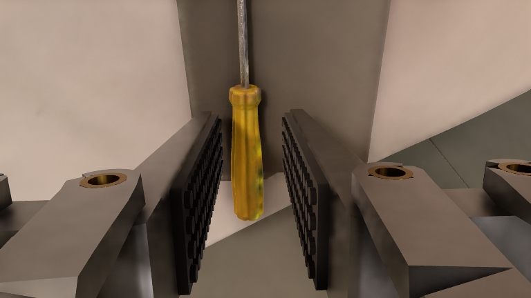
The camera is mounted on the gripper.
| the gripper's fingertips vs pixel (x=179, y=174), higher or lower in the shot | Higher. |
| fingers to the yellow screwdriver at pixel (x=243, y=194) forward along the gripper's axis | 0.7 in. |
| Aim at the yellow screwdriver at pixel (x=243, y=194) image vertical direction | Down. |
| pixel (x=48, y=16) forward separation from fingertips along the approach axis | 0.5 in. |
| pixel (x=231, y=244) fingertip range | 5.9 in. |
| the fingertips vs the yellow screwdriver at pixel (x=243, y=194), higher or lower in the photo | Higher. |
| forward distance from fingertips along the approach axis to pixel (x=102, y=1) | 0.5 in. |
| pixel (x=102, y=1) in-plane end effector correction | Left by 2.0 in; up by 1.8 in. |
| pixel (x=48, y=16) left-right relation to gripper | Left. |
